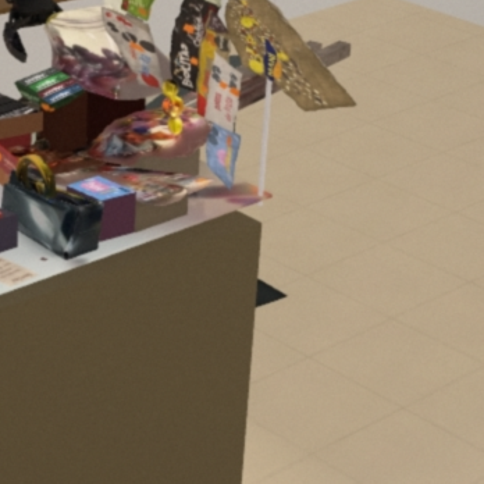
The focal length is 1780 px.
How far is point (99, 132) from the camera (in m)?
3.46
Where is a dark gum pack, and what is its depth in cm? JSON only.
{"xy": [13, 107], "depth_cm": 343.6}
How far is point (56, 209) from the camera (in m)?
3.13
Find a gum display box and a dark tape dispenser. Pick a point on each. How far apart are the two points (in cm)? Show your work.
Gum display box: pixel (53, 96), depth ~ 334.9 cm
Dark tape dispenser: pixel (75, 226), depth ~ 311.0 cm
Difference across the image ~ 24.7 cm
Depth difference = 334.9 - 311.0 = 23.9 cm
Total distance = sqrt(difference across the image**2 + depth difference**2) = sqrt(24.7**2 + 23.9**2) = 34.4 cm
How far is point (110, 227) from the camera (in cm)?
318.5
